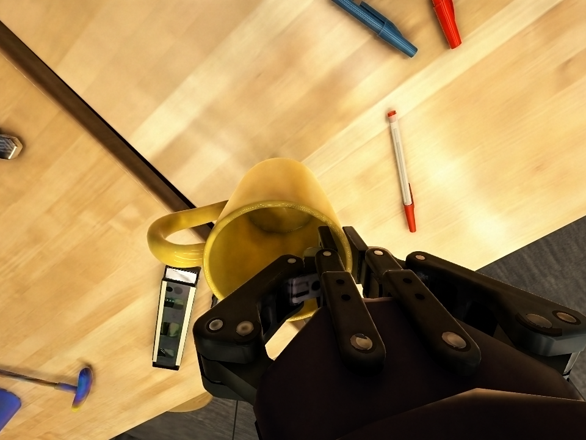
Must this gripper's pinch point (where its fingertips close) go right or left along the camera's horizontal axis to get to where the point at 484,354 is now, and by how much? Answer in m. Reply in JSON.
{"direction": "right", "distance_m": 0.026}

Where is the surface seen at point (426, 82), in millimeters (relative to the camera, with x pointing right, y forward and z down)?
(132, 238, -136)

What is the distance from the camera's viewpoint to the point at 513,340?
8.0 centimetres

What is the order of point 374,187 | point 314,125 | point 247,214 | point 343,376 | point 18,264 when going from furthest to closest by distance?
point 18,264 > point 374,187 > point 314,125 > point 247,214 > point 343,376

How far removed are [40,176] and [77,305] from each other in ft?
0.651

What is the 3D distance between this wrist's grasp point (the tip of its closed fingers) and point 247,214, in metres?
0.098

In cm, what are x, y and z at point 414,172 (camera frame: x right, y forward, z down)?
(14.1, 27.9, -5.6)

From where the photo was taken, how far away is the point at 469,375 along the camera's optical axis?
63 mm

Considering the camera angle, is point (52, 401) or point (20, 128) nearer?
point (20, 128)

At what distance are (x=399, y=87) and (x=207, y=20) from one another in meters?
0.189

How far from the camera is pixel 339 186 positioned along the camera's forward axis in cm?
28.3

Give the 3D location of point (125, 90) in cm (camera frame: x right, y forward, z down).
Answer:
(-16.3, 22.7, -12.6)

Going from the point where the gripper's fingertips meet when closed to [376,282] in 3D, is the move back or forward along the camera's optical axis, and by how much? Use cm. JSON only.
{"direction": "back", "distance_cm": 6.0}

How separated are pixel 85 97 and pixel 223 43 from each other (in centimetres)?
14.6

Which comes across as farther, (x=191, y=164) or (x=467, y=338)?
(x=191, y=164)

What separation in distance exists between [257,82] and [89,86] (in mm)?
161

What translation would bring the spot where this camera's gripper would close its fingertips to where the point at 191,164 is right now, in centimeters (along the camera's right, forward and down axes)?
(-14.2, 9.5, -7.6)

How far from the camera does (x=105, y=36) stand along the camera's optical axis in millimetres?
208

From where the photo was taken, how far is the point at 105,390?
0.444 meters

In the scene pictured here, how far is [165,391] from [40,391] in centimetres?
22.9

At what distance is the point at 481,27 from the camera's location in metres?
0.220

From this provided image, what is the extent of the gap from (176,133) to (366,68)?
202 millimetres

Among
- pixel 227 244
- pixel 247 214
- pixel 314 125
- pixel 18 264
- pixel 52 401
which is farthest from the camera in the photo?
pixel 52 401

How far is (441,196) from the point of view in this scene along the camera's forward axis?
29.5 cm

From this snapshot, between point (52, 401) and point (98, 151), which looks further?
point (52, 401)

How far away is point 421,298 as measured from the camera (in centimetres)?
8.3

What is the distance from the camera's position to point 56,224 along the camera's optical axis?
11.28 inches
